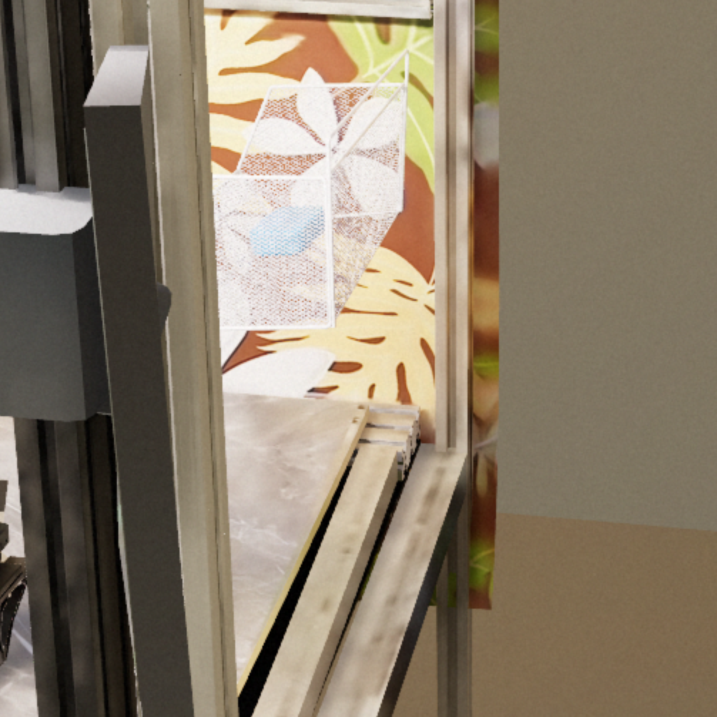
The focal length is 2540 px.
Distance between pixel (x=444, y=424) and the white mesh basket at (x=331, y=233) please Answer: About 0.58m, straight-line.
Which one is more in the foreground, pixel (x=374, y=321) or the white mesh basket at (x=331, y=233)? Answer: the white mesh basket at (x=331, y=233)
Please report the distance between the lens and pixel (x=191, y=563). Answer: Roughly 1.17m from the viewpoint.
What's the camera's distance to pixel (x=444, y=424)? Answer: 2.28m or so.
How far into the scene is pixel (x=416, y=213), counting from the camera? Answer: The camera is 2.23m from pixel (x=416, y=213).
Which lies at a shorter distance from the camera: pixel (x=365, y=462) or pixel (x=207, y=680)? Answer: That would be pixel (x=207, y=680).
